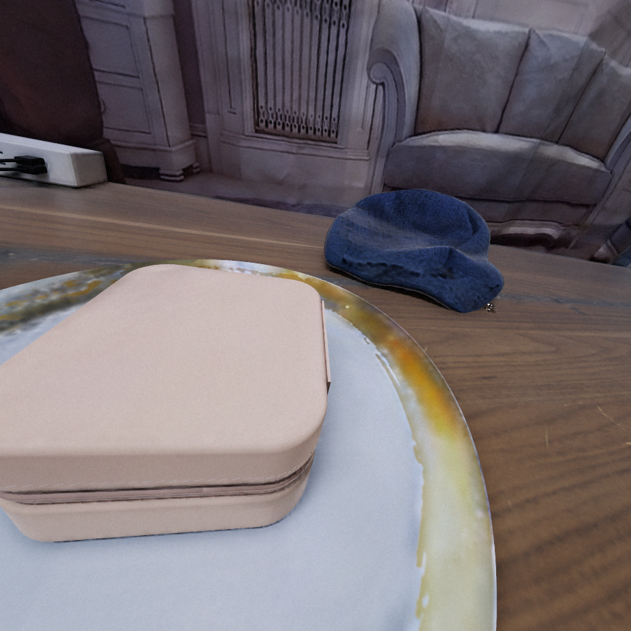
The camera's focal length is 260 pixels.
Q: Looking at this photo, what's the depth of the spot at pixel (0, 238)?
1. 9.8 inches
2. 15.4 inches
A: 1.
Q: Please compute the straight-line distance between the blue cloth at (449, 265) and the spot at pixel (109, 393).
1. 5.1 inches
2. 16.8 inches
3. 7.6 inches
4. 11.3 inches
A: 4.
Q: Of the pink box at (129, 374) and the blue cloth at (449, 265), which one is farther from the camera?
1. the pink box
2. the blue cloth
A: 2.
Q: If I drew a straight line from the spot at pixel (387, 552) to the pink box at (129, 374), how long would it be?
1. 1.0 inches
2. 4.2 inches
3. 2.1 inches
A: 2.
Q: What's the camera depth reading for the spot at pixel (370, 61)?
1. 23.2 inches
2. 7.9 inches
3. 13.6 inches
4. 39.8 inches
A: 3.
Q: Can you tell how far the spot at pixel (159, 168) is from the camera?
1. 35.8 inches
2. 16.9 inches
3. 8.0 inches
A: 2.
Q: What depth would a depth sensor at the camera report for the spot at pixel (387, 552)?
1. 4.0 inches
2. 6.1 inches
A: 1.
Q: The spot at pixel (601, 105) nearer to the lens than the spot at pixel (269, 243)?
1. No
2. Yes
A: 1.
